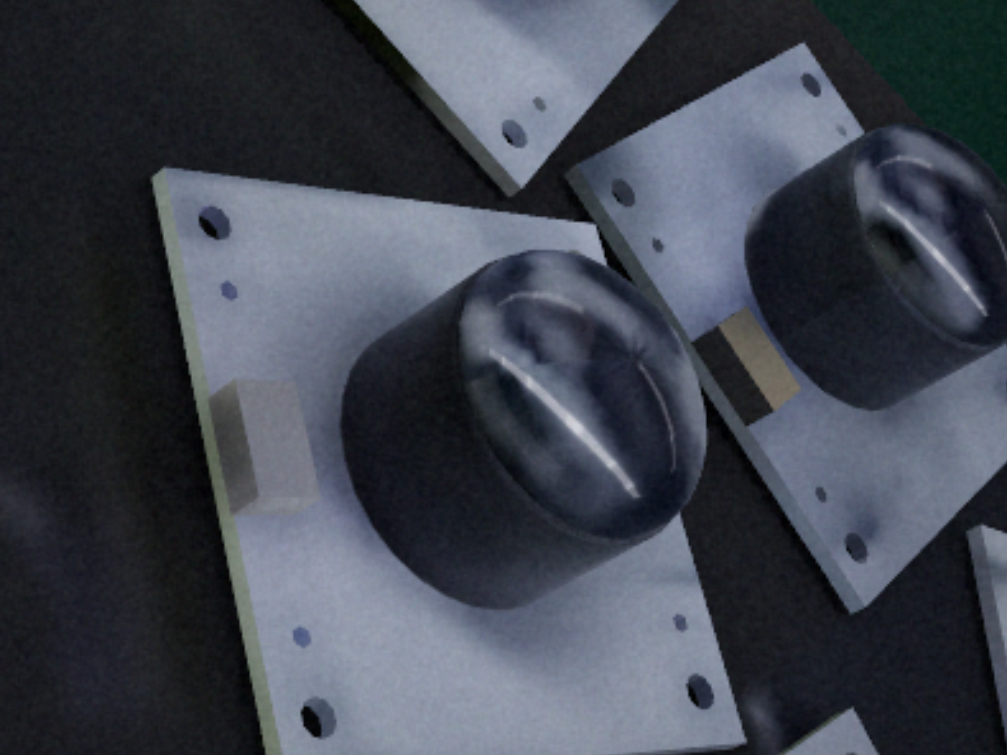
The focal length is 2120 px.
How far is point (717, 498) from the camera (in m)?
0.167
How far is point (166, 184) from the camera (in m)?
0.143
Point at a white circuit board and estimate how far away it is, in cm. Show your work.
Pixel: (901, 348)
Endpoints: (723, 87), (984, 485)
Apparent size = sqrt((984 - 723)**2 + (485 - 87)**2) = 476 px
True size ~ 4.2 cm
Depth = focal length * true size / apparent size = 2120 * 4.2 / 476 = 18.7 cm
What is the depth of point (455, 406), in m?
0.134
